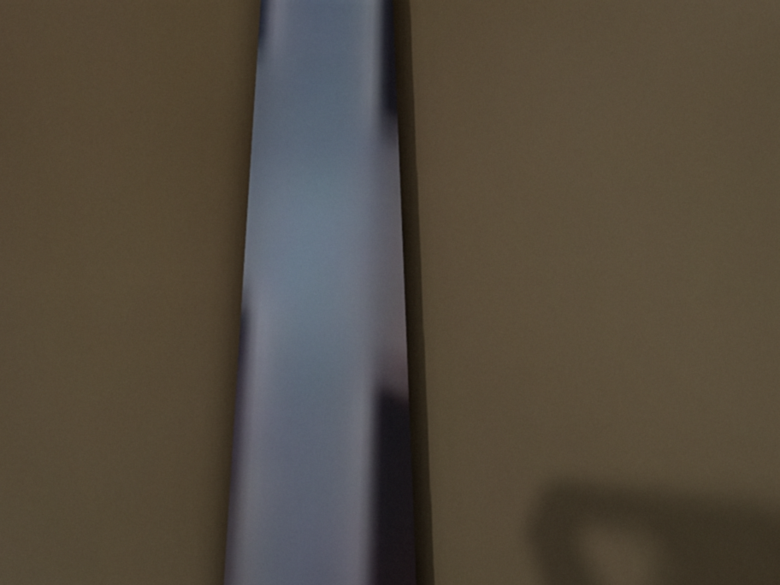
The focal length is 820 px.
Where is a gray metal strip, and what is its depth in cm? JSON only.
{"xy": [305, 206], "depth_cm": 22.9}
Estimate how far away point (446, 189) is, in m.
0.236
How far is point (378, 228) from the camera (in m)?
0.227
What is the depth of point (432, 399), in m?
0.221
